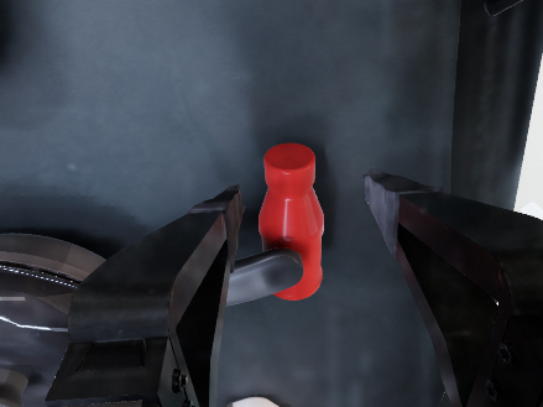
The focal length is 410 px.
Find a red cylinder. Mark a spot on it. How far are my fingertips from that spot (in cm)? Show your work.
Where the fingertips would meet: at (301, 185), depth ≈ 15.3 cm
Red cylinder: at (292, 173), depth ≈ 15.0 cm
Forward = object depth − fingertip depth = 15.0 − 15.3 = -0.3 cm
Right of the fingertips ≈ -0.4 cm
Down from the fingertips ≈ -0.5 cm
Distance = √(forward² + right² + down²) = √((-0.3)² + (-0.4)² + (-0.5)²) = 0.7 cm
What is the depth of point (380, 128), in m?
0.17
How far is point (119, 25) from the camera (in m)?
0.14
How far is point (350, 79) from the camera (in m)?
0.16
